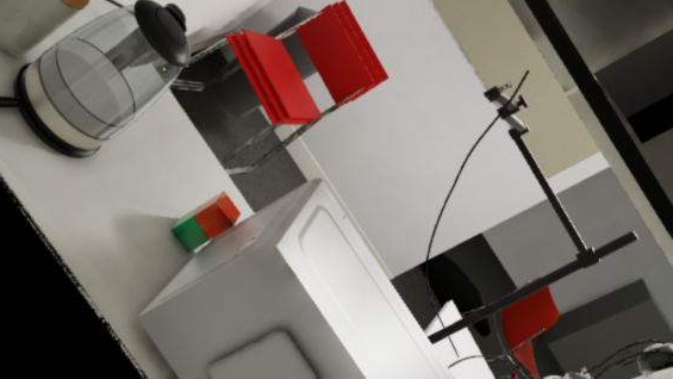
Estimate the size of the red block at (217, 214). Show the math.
Physical size ≈ 6.7 cm
Edges: (201, 227), (233, 203)
Size in pixels = sqrt((233 - 201)^2 + (227 - 203)^2) = 40 px
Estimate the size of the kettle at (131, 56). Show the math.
Physical size ≈ 25.1 cm
Edges: (42, 120), (185, 19)
Size in pixels = sqrt((185 - 42)^2 + (120 - 19)^2) = 175 px
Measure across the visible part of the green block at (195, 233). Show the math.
Physical size ≈ 6.1 cm
Edges: (184, 215), (202, 245)
Size in pixels = sqrt((202 - 184)^2 + (245 - 215)^2) = 35 px
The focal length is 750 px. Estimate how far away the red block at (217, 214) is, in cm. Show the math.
Depth = focal length * physical size / size in pixels = 750 * 6.7 / 40 = 125.6 cm
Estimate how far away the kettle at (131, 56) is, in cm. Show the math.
Depth = focal length * physical size / size in pixels = 750 * 25.1 / 175 = 107.6 cm
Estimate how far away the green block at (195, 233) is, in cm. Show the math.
Depth = focal length * physical size / size in pixels = 750 * 6.1 / 35 = 130.7 cm
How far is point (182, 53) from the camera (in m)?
1.069
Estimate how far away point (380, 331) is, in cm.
108.6
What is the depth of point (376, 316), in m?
1.105
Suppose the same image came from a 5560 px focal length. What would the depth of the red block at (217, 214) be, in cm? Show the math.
Depth = focal length * physical size / size in pixels = 5560 * 6.7 / 40 = 931.3 cm
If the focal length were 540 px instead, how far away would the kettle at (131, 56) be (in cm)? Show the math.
Depth = focal length * physical size / size in pixels = 540 * 25.1 / 175 = 77.5 cm
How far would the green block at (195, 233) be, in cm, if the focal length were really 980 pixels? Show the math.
Depth = focal length * physical size / size in pixels = 980 * 6.1 / 35 = 170.8 cm
